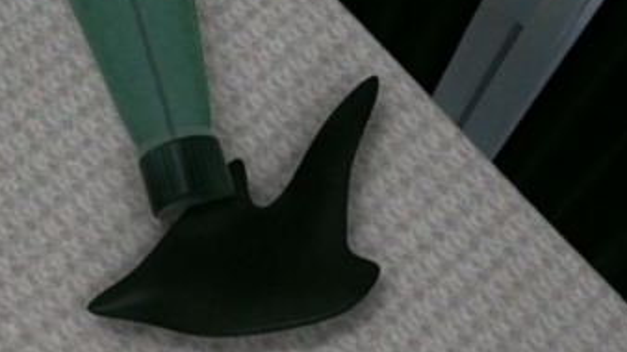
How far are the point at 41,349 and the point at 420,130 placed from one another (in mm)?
170

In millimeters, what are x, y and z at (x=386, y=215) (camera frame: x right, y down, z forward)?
(28, 15, 464)

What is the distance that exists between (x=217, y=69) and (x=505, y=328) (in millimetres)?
149

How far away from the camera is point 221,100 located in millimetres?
474

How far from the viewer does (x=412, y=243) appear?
461 mm

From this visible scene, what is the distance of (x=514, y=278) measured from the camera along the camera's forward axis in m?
0.462

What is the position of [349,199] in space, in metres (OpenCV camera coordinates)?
(0.014, 0.009, 0.465)

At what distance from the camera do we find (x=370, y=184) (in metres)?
0.469

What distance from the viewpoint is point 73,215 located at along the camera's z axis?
444mm

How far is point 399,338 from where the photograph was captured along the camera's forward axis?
444 mm

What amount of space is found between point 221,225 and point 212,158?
24mm

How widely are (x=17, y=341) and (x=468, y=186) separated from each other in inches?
7.16

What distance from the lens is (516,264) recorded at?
0.464 meters

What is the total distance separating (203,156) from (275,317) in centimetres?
6.3

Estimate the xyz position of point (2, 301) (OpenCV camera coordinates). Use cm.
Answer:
(-11.2, 4.5, 42.6)

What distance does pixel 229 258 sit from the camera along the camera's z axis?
42.7cm

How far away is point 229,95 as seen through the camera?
1.559 feet
